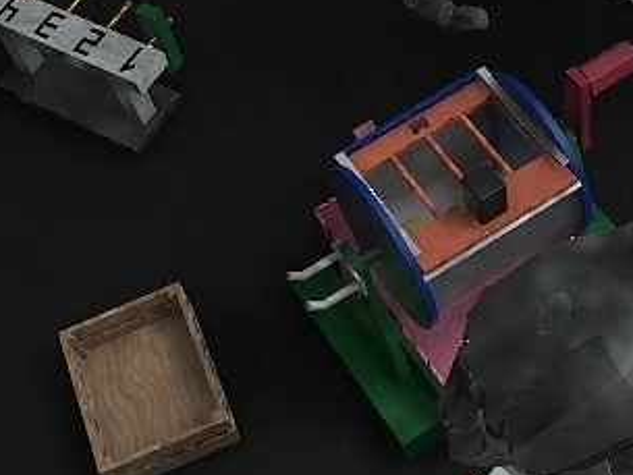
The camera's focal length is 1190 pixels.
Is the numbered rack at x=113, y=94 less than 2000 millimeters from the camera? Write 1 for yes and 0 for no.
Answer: 1
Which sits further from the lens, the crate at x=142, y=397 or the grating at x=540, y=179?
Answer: crate
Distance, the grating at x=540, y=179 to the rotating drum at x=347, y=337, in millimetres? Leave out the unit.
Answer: 182
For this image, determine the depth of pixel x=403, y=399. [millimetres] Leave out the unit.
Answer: 733
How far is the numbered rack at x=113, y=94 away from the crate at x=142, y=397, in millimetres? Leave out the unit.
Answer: 269
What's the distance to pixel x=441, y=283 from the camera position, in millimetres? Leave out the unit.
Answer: 649
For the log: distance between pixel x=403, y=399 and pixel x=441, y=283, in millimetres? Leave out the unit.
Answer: 114
